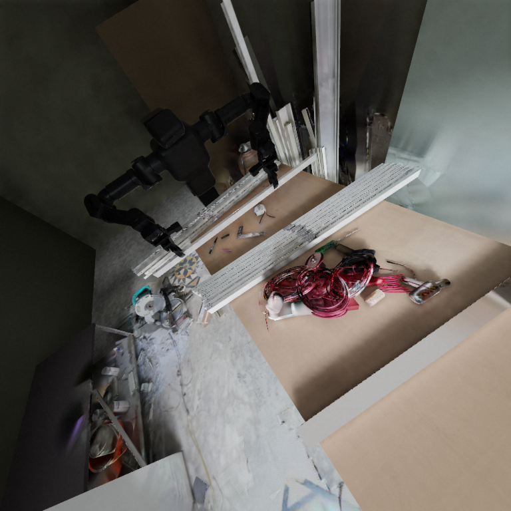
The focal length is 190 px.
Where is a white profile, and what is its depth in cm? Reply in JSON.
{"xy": [269, 189], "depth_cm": 119.9}
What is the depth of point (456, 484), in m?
0.453
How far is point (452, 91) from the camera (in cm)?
77.7
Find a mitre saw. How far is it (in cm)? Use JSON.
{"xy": [170, 305], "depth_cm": 225.1}
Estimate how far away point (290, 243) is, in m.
0.972
